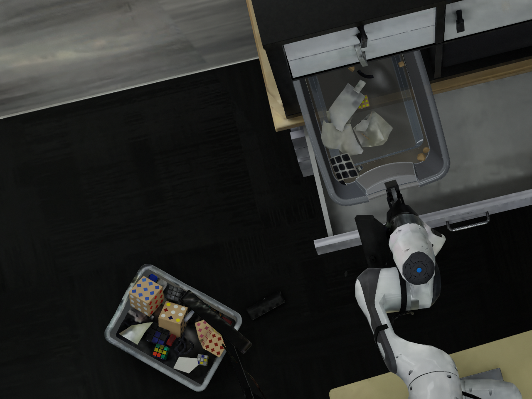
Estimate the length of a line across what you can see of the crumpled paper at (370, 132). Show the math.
Actual size: about 8.2 cm
Opposite edges: (360, 143), (384, 119)
Size in pixels = sqrt((384 - 360)^2 + (143 - 119)^2) = 34 px
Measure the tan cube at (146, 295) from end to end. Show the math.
Actual size: about 9.8 cm
Opposite edges: (135, 308), (157, 283)
Size in pixels = sqrt((157 - 135)^2 + (308 - 283)^2) = 33 px
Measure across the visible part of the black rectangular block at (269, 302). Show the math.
Actual size: about 10.9 cm
Opposite edges: (248, 314), (282, 296)
Size in pixels = sqrt((282 - 248)^2 + (314 - 296)^2) = 38 px
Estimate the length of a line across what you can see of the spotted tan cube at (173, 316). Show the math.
Actual size: about 7.8 cm
Opposite edges: (169, 331), (177, 304)
Size in pixels = sqrt((177 - 169)^2 + (331 - 304)^2) = 28 px
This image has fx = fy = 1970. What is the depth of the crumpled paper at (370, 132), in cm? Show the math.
Distance = focal length * actual size / size in pixels = 1970 * 8.2 / 34 = 475.1 cm
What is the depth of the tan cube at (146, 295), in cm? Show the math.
Distance = focal length * actual size / size in pixels = 1970 * 9.8 / 33 = 585.0 cm
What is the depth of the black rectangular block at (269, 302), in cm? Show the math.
Distance = focal length * actual size / size in pixels = 1970 * 10.9 / 38 = 565.1 cm
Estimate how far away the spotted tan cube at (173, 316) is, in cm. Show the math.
Distance = focal length * actual size / size in pixels = 1970 * 7.8 / 28 = 548.8 cm
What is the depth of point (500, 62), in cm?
476.8
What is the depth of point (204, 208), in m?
5.671
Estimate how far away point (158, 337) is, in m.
5.516
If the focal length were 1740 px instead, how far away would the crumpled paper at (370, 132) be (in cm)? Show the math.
Distance = focal length * actual size / size in pixels = 1740 * 8.2 / 34 = 419.6 cm
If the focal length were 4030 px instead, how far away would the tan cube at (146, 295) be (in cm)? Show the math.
Distance = focal length * actual size / size in pixels = 4030 * 9.8 / 33 = 1196.8 cm
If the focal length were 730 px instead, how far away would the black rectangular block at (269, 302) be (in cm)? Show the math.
Distance = focal length * actual size / size in pixels = 730 * 10.9 / 38 = 209.4 cm
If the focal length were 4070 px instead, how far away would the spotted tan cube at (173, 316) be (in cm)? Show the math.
Distance = focal length * actual size / size in pixels = 4070 * 7.8 / 28 = 1133.8 cm
